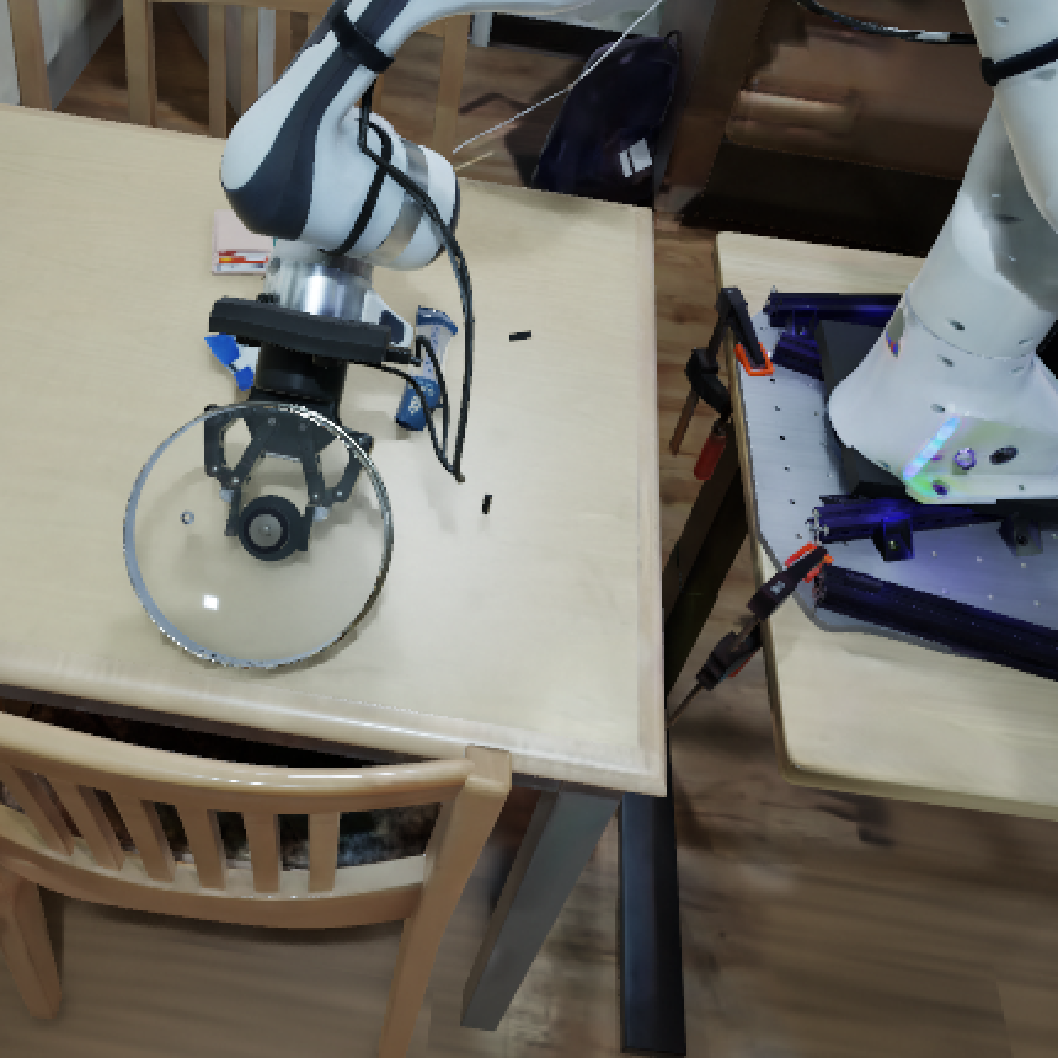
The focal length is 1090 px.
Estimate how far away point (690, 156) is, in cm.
244.1
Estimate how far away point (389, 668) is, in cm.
86.0
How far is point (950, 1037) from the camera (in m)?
1.444
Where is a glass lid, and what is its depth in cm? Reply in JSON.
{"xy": [242, 500], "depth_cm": 87.0}
